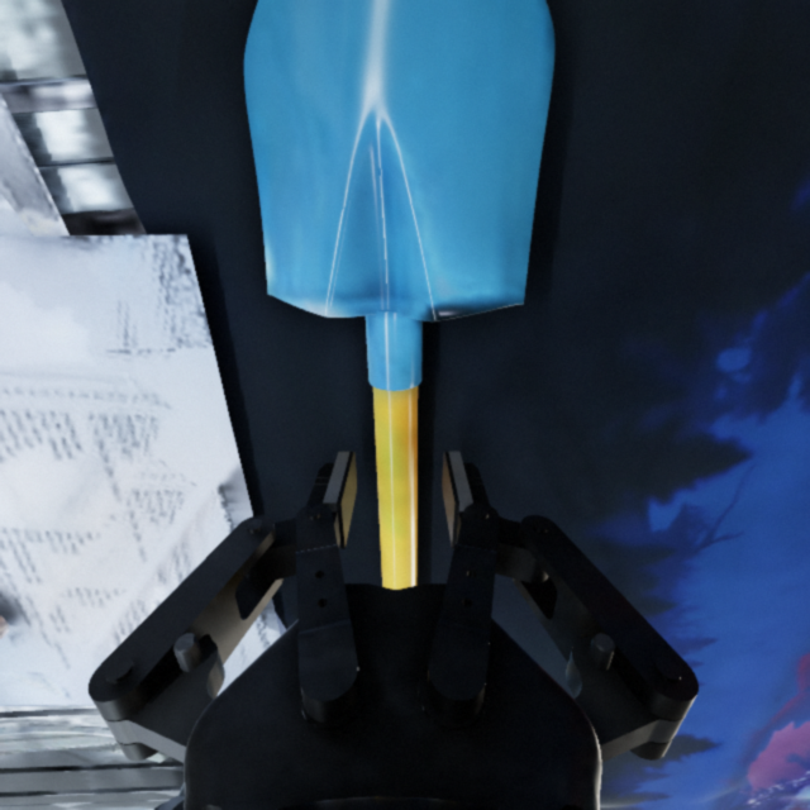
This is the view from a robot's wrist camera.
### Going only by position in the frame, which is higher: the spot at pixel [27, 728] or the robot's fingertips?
the robot's fingertips

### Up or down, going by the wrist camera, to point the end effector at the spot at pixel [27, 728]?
down

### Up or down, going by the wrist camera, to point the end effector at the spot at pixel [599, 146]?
up

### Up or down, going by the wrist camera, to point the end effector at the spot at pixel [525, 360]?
up

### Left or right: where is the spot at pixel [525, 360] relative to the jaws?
right

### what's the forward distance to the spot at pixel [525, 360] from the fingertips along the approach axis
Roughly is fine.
0.02 m

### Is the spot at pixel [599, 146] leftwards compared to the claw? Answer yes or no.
no

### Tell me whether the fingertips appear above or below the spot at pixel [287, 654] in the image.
above

